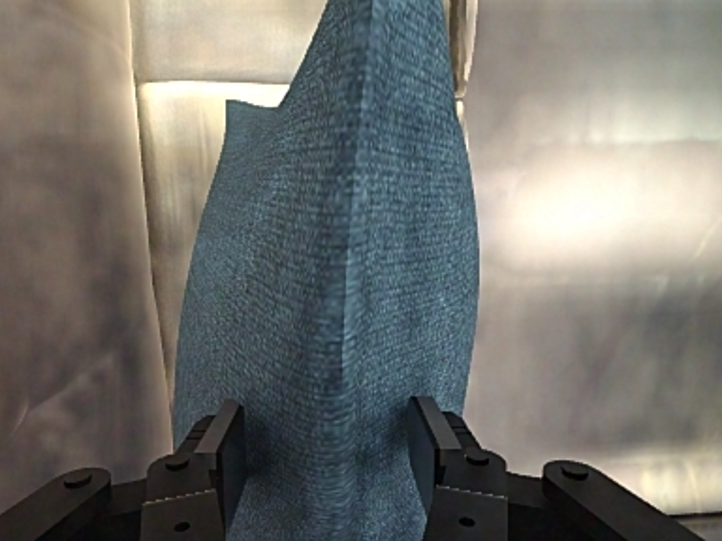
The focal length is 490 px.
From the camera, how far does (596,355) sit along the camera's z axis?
3.434 ft

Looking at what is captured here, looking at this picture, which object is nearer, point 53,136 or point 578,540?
point 578,540

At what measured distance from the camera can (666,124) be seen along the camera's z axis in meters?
0.95

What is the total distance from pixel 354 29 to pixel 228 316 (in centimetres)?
9.2

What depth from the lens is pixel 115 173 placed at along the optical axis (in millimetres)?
323

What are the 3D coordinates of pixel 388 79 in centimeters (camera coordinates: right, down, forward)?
(0.5, -3.8, 9.7)

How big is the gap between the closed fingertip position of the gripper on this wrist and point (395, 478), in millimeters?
28

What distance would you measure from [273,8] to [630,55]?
0.72m

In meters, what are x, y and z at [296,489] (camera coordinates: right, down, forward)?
(-0.017, 0.057, 0.127)

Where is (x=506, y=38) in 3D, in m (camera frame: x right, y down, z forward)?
(0.256, -0.410, 0.876)

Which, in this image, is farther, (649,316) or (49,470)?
(649,316)

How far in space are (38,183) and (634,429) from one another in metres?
1.22

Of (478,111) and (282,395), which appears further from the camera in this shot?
(478,111)

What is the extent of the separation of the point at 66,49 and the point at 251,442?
248 mm

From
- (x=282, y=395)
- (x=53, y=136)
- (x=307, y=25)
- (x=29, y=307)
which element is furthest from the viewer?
(x=307, y=25)

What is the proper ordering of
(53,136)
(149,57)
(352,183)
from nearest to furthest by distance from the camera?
1. (352,183)
2. (53,136)
3. (149,57)

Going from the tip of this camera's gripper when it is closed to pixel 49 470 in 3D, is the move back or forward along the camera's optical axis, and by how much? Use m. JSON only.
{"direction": "forward", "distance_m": 0.094}

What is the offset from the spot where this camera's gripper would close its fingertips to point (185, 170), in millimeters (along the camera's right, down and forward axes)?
(-169, -150, 340)

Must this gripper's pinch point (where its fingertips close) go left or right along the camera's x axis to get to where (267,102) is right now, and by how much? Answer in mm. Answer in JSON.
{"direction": "left", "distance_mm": 90}

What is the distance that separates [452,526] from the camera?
7.6cm

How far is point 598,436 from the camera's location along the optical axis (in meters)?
1.09

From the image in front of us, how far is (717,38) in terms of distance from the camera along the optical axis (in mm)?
922

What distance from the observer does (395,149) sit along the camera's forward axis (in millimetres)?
107

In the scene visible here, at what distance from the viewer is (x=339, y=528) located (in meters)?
0.13

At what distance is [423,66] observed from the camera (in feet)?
0.35

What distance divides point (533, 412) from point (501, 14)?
2.575ft

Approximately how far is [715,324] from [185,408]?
1.19m
